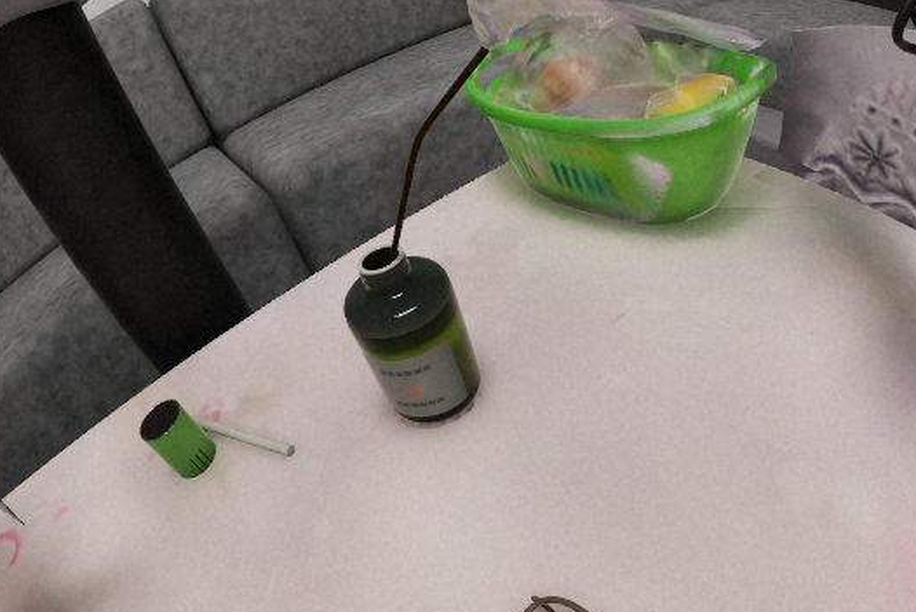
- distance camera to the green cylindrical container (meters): 0.323
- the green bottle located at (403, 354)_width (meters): 0.057
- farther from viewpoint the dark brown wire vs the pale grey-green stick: pale grey-green stick
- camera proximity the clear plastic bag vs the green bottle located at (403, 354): green bottle
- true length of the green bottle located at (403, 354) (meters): 0.102
